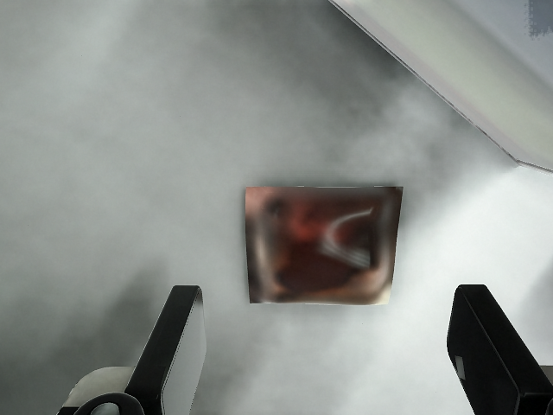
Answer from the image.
The small reddish-brown rectangle at (x=350, y=229) is how far from the camera, in centimetres? Digits only.
15.9
How far off is the point at (x=381, y=249) from the small reddish-brown rectangle at (x=350, y=229), in centimetres? Digits only.
1.4
Let me know the depth of the point at (x=158, y=108). Measure in centimetres. Digits only.
16.8
Let me know how far beyond the point at (x=525, y=373) the point at (x=438, y=236) sits along the viewing direction. Measure in centimetres. Digits only.
8.8
Work out how far the point at (x=228, y=43) is from the camera's viewpoint. Measure in centimetres. Digits only.
16.2
Depth reading at the point at (x=224, y=64), in centimetres? Digits only.
16.4
How far off is the point at (x=419, y=194) from whoever took this picture, in centimetres? Digits only.
17.1
Let me know the depth of the point at (x=381, y=249). Measure in centimetres. Digits only.
16.3
